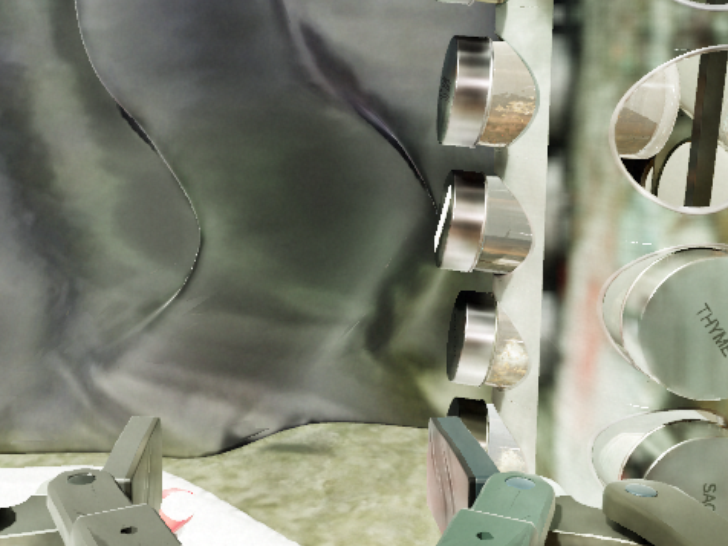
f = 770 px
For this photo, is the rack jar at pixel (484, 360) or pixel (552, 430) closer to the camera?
Between the rack jar at pixel (484, 360) and pixel (552, 430), the one that comes first in depth is pixel (552, 430).

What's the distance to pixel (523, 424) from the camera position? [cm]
The estimated depth of pixel (523, 424) from the camera is 35.7 cm.

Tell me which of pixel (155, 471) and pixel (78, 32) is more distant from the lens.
Of pixel (155, 471) and pixel (78, 32), the one farther from the camera is pixel (78, 32).

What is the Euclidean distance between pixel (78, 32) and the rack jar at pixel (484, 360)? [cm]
From pixel (78, 32) to the rack jar at pixel (484, 360) it is 39.7 cm.

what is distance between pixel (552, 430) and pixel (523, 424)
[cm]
As the crow flies, pixel (552, 430) to pixel (523, 424) is 6.2 cm.

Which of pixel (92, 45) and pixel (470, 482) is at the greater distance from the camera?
Comparing how far pixel (92, 45) and pixel (470, 482) are from the camera, the farther is pixel (92, 45).

